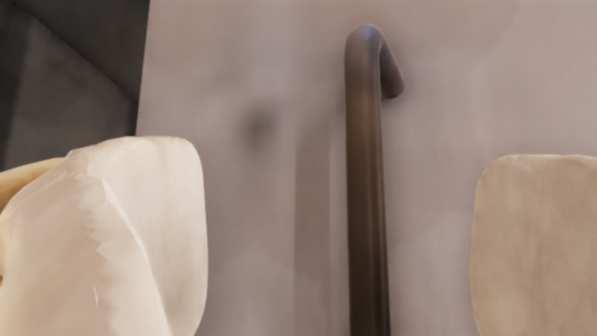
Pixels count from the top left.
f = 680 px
what depth is pixel (81, 90) at
Use a full sentence.
=> The range from the camera to pixel (81, 90) is 513 mm.
I want the one farther from the camera, pixel (522, 152) or pixel (517, 165). Use a full sentence.
=> Ranking pixel (522, 152) and pixel (517, 165) by depth, the farther comes out as pixel (522, 152).
Less than 50 mm between the lens and pixel (574, 202)?
=> No
Depth of pixel (354, 217) from the viewer? Use a full sentence.
=> Pixel (354, 217) appears at a camera distance of 120 mm.
Between pixel (519, 292) and pixel (354, 217), how far is it? Use a full sentence.
=> Between pixel (354, 217) and pixel (519, 292), the distance is 37 mm.
Work out which of pixel (532, 47) and pixel (519, 292) is closer to the camera. Use a full sentence.
=> Comparing pixel (532, 47) with pixel (519, 292), the nearer to the camera is pixel (519, 292).
